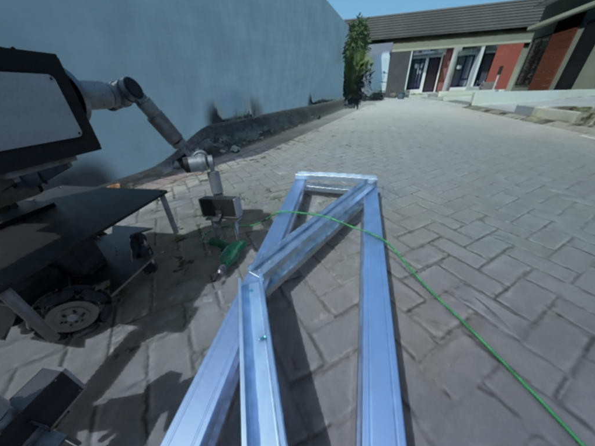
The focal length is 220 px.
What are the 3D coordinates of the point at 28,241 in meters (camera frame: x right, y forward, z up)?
(-0.683, 0.549, -0.049)

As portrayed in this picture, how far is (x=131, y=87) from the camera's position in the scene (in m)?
0.758

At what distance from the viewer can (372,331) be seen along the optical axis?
21.26 inches

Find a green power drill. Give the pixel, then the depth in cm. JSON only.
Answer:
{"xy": [233, 253], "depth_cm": 93.0}

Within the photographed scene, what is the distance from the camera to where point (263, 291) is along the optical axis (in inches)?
24.37

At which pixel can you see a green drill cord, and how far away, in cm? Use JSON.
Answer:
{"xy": [492, 351], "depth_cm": 60.0}

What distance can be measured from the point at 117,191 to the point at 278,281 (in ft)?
2.328

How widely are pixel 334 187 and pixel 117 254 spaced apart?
4.071ft

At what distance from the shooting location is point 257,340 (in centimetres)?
53.3

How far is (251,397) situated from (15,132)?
760mm

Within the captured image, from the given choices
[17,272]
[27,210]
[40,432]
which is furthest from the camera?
[27,210]

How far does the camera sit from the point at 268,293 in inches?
28.85

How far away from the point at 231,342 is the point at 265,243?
411mm

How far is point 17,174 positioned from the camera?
493 millimetres

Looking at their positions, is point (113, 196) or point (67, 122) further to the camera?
point (113, 196)

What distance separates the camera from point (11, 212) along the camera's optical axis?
2.168 feet

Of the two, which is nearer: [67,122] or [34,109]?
[34,109]

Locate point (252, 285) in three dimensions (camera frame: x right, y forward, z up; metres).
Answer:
(-0.140, 0.681, -0.197)

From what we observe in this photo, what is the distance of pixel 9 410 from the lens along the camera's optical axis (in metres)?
0.332
